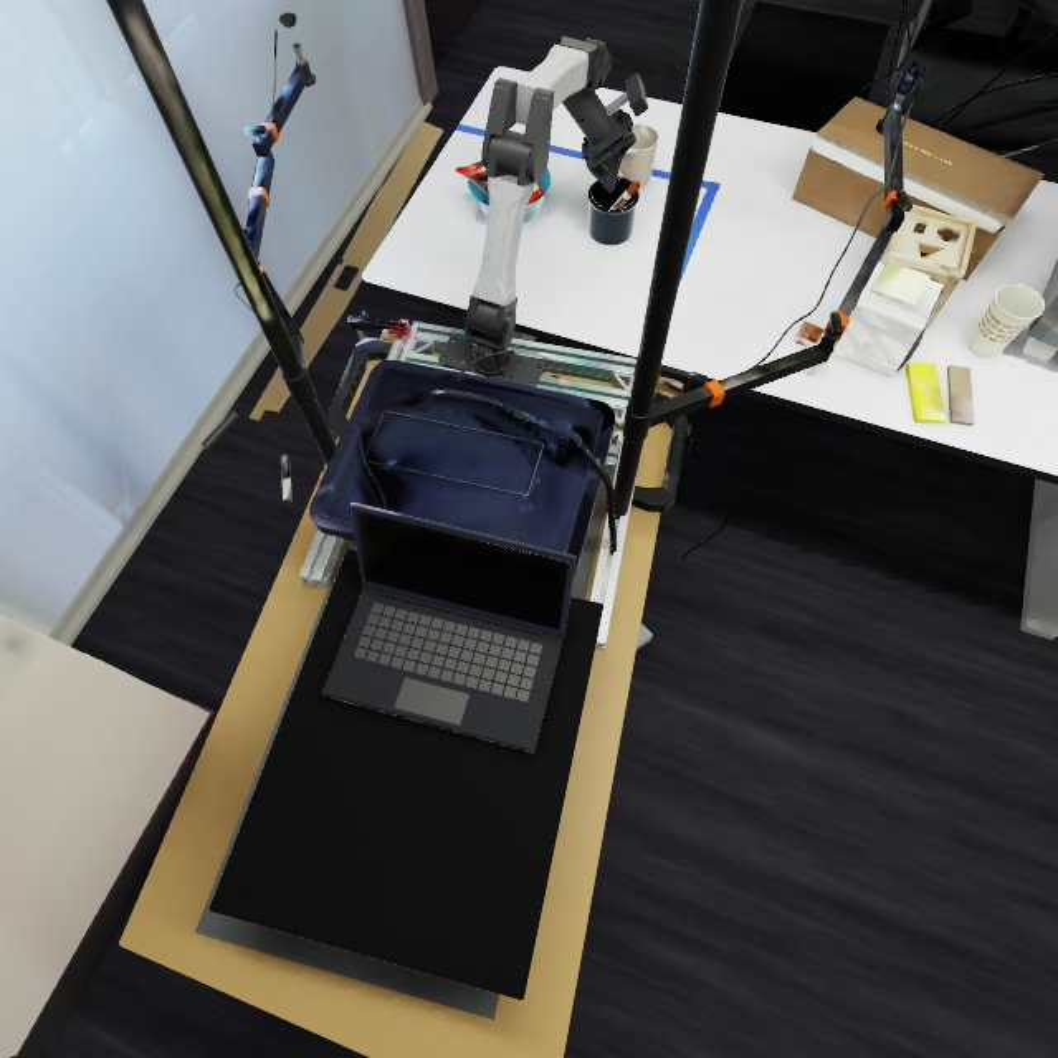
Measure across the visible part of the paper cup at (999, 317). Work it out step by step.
True size ≈ 7.4 cm
Edge pixels: (988, 305), (1016, 335)
Size in the image = √((1016 - 988)² + (335 - 305)²) = 41 px
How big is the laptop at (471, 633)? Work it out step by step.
True size ≈ 28.8 cm
Edge pixels: (357, 606), (558, 655)
Size in the image = √((558 - 357)² + (655 - 606)²) = 207 px
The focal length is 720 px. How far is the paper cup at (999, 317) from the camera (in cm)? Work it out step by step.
Distance from the camera = focal length · true size / size in the image = 720 · 7.4 / 41 = 130.0 cm
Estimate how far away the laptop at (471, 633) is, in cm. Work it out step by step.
Distance from the camera = focal length · true size / size in the image = 720 · 28.8 / 207 = 100.2 cm
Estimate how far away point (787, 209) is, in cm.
154.8
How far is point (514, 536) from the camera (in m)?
1.037
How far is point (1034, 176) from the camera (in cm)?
138.1
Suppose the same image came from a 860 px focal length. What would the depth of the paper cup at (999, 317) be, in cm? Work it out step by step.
Distance from the camera = focal length · true size / size in the image = 860 · 7.4 / 41 = 155.2 cm
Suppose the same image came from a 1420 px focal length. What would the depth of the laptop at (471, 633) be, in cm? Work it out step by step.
Distance from the camera = focal length · true size / size in the image = 1420 · 28.8 / 207 = 197.6 cm
